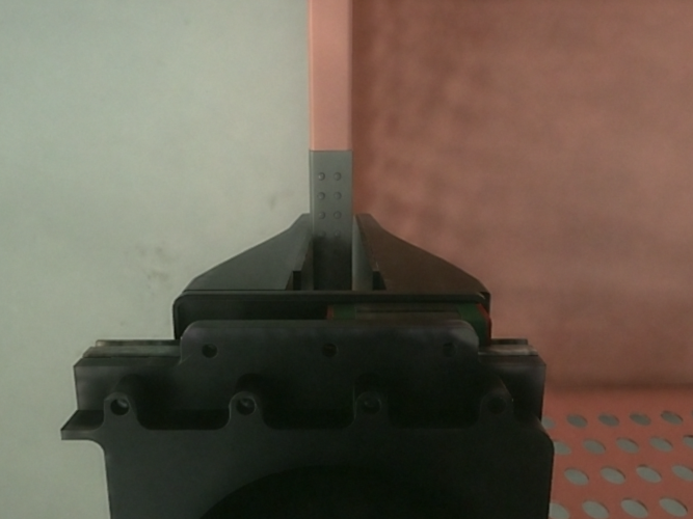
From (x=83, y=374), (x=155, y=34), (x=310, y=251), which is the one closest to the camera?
(x=83, y=374)

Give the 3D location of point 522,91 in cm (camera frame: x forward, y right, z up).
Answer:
(21.9, 7.3, 7.1)

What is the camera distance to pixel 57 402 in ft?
0.894

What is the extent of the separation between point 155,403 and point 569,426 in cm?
21.2

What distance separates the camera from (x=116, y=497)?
9.1 cm

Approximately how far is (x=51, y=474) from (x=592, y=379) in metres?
0.282

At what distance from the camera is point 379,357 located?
0.092 metres

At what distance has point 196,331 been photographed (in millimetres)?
89

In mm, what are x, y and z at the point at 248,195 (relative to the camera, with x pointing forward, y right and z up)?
(238, -44, 29)

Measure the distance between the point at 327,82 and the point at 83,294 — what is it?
0.585 ft

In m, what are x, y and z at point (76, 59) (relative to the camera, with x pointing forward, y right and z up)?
(0.214, -0.113, 0.083)

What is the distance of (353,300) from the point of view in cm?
10.3

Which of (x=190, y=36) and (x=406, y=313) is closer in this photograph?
(x=406, y=313)

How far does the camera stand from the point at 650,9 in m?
0.210

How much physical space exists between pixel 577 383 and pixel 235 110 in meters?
0.210

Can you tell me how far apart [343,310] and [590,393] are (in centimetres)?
21.7

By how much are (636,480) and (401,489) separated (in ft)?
0.586

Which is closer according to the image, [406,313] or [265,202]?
[406,313]

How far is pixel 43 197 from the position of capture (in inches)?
9.23

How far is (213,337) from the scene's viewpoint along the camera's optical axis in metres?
0.090

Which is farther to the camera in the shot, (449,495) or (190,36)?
(190,36)

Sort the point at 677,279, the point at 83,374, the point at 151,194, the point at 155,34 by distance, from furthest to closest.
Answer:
the point at 677,279 > the point at 151,194 > the point at 155,34 > the point at 83,374

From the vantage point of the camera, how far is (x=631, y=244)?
0.813 feet
